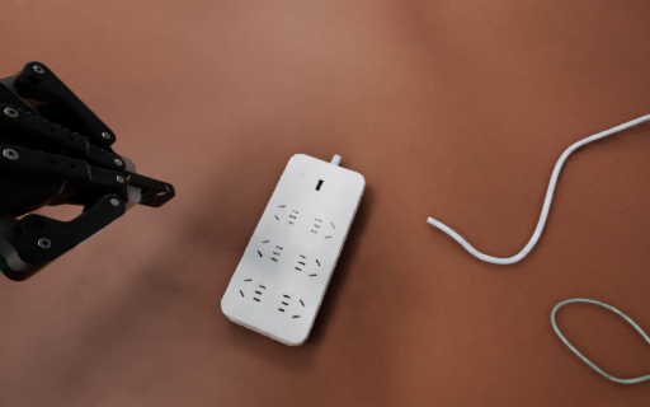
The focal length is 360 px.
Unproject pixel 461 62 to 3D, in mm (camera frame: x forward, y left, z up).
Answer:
(492, -186, 191)

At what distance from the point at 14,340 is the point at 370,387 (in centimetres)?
34.0

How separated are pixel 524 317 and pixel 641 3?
1.743ft

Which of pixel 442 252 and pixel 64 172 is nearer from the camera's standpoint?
pixel 64 172

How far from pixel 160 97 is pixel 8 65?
0.708ft

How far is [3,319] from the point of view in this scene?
352 millimetres

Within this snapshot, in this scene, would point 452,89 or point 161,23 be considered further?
point 161,23

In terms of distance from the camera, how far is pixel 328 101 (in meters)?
0.463

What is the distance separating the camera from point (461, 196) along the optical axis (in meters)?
0.412

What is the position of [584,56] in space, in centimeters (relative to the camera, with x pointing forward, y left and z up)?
(49.9, -35.9, 20.3)

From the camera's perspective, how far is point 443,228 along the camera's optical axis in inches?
14.97

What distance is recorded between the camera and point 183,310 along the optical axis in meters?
0.358

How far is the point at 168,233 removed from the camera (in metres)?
0.389

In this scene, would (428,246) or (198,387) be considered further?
(428,246)

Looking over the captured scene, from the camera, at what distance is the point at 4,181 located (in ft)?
0.545

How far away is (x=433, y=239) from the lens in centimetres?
39.1

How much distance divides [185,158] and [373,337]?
290mm
